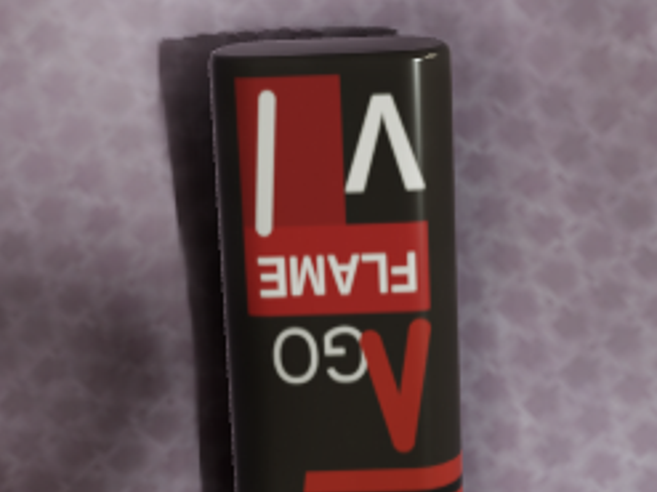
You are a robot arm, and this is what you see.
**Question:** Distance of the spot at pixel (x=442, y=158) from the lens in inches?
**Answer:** 6.7 inches

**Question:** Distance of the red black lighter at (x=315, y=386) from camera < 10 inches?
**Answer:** Yes

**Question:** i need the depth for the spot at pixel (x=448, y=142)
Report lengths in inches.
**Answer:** 6.7 inches

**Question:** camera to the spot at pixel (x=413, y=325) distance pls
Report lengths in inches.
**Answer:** 6.8 inches

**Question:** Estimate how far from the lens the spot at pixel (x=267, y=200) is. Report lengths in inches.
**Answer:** 6.7 inches

